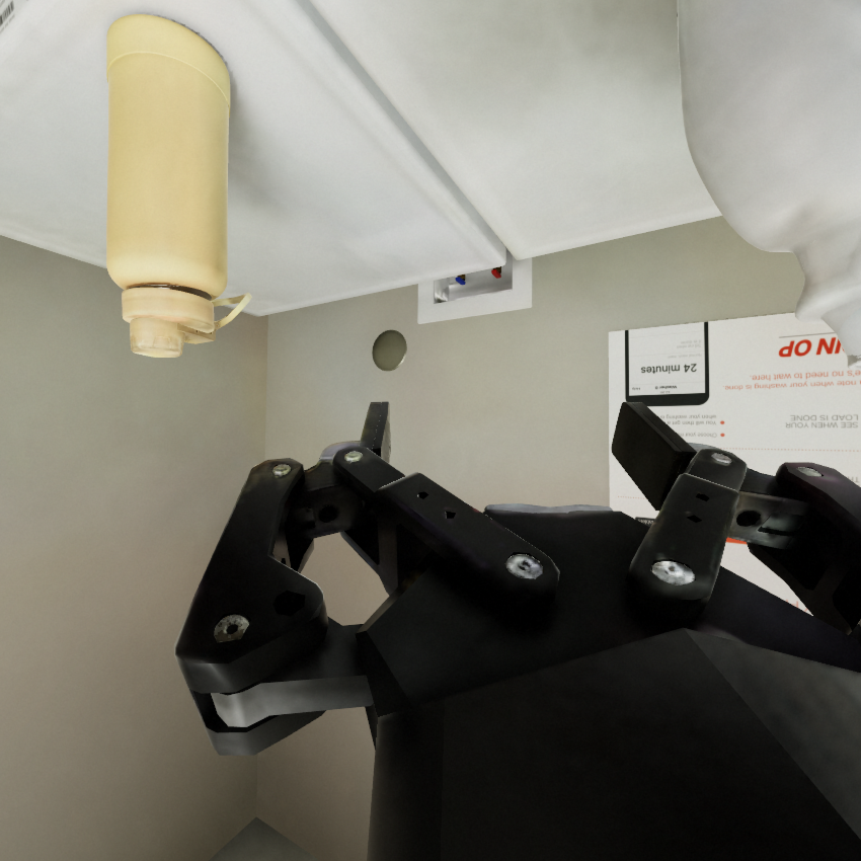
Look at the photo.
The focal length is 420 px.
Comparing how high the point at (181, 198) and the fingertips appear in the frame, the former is higher.
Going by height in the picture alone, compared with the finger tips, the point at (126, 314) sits higher.
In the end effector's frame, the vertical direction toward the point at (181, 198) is up.
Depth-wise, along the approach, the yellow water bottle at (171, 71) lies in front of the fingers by 26 centimetres.
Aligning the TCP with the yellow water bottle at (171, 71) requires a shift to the left.
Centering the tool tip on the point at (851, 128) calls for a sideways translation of 11 centimetres to the right.
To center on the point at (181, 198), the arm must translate left.
